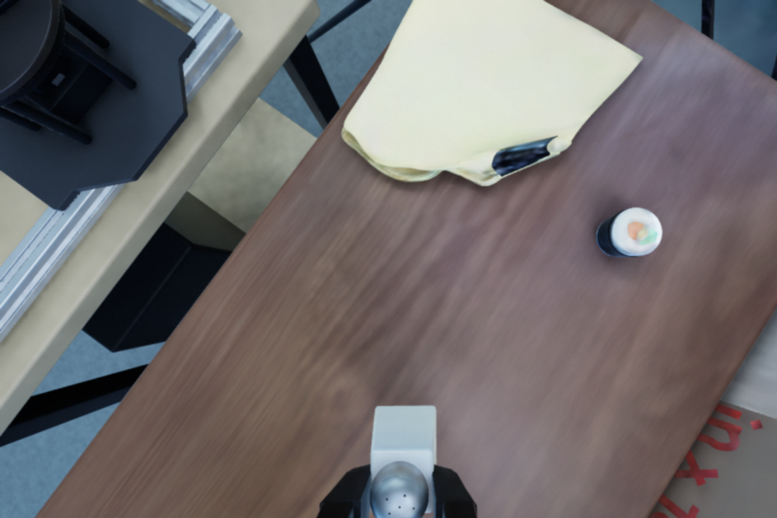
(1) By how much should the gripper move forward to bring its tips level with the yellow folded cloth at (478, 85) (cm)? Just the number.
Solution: 6.3
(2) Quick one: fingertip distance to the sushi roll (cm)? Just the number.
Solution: 19.3
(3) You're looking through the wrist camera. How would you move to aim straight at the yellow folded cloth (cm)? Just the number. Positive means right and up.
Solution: +4.8, +23.4
